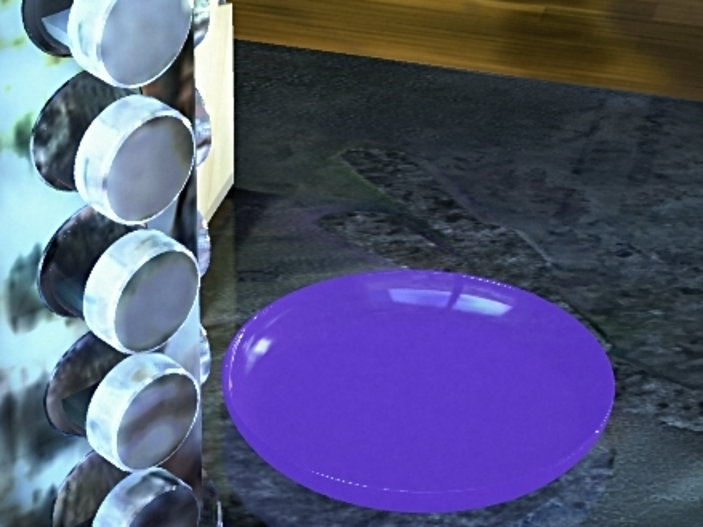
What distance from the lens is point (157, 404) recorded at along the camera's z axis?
977 millimetres

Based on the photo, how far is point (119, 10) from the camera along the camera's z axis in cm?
87.7

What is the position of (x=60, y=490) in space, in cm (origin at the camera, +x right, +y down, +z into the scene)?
(-11.8, 9.2, 101.1)

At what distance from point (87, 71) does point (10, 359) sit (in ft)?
0.389

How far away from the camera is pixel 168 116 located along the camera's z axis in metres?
0.916

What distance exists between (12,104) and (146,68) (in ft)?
0.172

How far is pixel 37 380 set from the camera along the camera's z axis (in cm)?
97.8

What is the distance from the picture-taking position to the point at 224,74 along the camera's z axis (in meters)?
1.322

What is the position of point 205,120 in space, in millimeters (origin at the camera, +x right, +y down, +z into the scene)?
(-61, -60, 1056)

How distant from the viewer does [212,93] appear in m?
1.305

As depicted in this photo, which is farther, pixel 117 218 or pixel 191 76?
pixel 191 76

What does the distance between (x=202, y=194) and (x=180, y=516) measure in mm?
331

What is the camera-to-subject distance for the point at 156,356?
0.981 m

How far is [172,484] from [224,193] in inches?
14.75

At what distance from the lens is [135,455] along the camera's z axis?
0.980 meters

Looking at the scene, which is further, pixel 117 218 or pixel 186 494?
pixel 186 494

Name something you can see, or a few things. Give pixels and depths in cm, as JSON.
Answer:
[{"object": "purple plate", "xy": [516, 396], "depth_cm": 120.9}]
